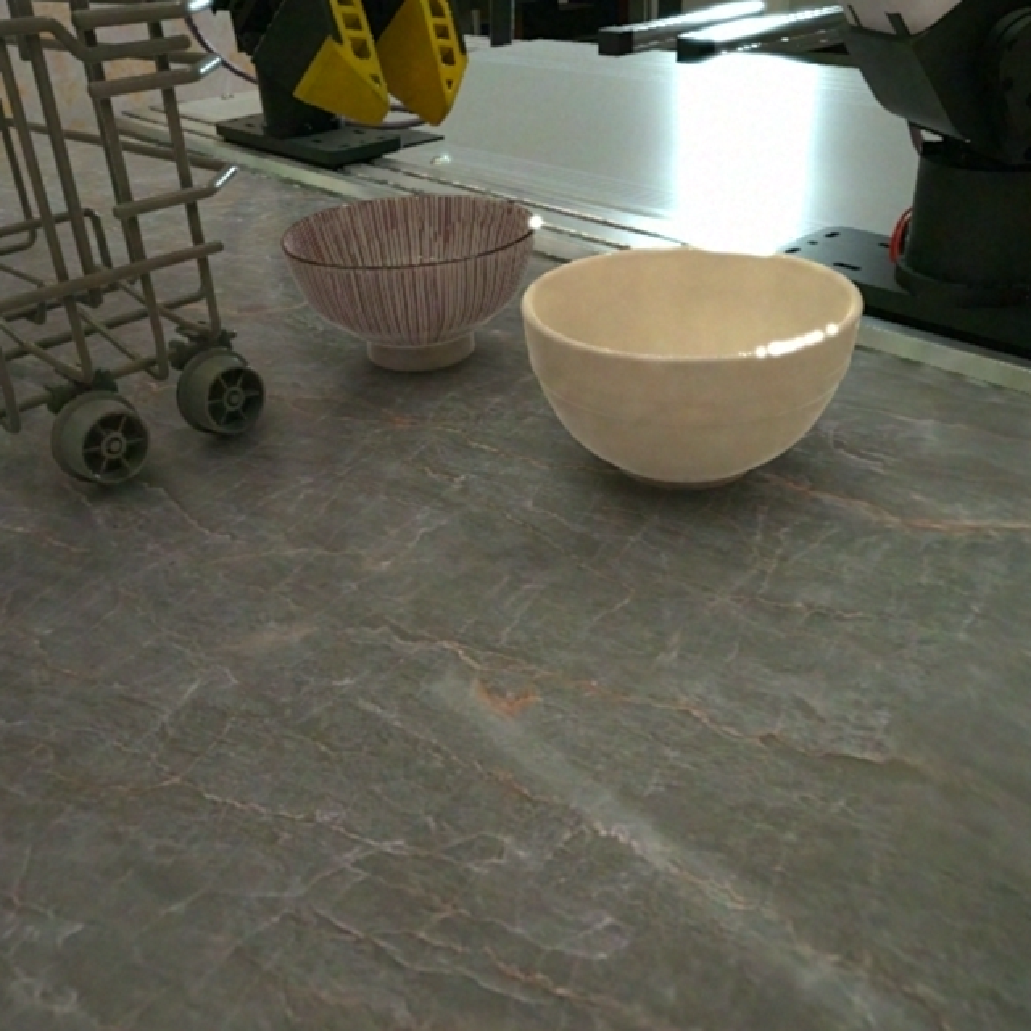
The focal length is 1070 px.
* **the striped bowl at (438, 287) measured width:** 0.097 m
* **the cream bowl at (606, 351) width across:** 0.100 m
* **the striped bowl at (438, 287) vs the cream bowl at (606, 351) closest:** the cream bowl
